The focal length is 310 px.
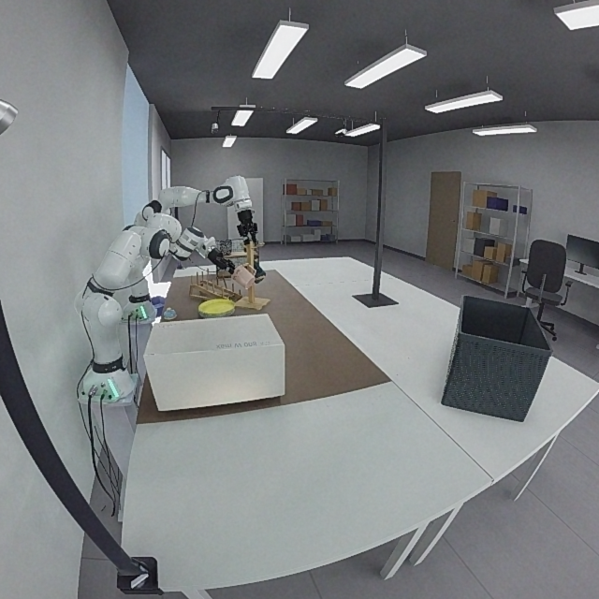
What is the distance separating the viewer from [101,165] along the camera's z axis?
1813mm

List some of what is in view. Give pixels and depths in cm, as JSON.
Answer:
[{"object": "yellow plate", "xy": [223, 304], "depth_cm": 153.1}, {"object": "dark gray crate", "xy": [489, 366], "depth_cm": 70.9}, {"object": "white toaster oven", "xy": [184, 379], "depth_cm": 72.7}, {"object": "wooden plate rack", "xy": [197, 286], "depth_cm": 166.0}, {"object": "wooden mug rack", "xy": [243, 303], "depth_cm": 159.5}, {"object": "pink mug", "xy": [249, 279], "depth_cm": 148.4}]

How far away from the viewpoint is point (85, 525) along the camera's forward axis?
248 millimetres

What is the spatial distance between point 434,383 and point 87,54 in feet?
8.390

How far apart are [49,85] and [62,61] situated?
21.8 cm

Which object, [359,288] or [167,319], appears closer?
[167,319]

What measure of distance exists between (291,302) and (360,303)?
379 mm

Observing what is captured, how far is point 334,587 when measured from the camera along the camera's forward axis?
0.803m

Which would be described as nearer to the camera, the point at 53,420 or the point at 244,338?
the point at 244,338

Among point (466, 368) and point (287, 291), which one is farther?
point (287, 291)

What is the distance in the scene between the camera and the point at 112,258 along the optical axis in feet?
2.953

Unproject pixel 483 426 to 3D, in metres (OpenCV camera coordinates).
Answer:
(0.516, 0.356, 0.701)

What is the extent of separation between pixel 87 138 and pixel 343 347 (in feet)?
6.617

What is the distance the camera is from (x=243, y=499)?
0.528 meters

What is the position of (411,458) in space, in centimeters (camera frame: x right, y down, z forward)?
(26.7, 37.8, 62.9)

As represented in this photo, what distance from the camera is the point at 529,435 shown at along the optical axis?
2.063 ft

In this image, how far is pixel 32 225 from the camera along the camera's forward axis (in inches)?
36.79

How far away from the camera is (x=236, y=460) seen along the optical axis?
630mm
